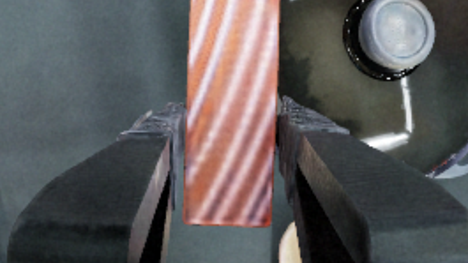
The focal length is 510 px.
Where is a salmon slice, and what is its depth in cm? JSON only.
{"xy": [232, 59], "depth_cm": 14.2}
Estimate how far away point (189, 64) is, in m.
0.142
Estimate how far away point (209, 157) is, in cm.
14.3
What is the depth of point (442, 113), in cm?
17.9
